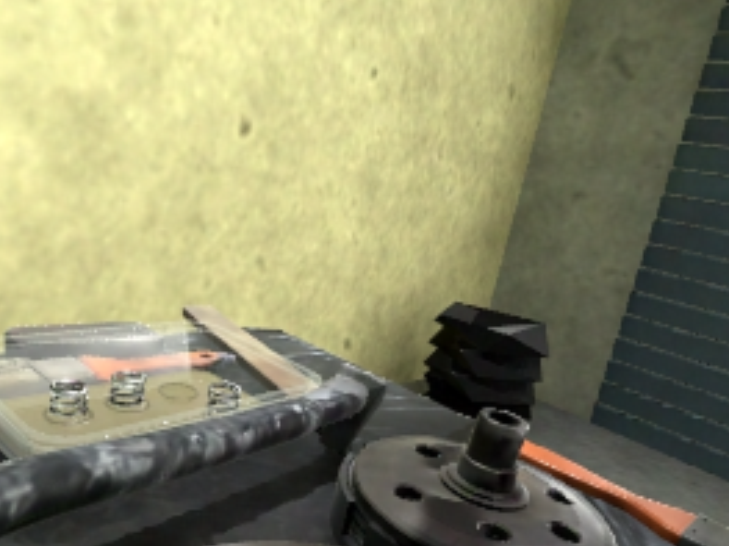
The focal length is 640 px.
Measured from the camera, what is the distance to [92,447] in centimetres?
20.8

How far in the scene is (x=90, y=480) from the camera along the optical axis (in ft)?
0.651

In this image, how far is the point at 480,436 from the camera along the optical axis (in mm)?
269

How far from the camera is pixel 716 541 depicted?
0.326 m

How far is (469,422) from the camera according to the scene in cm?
44.5

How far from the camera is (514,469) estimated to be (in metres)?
0.271

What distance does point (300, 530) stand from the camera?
0.884 ft

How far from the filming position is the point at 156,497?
0.266 m
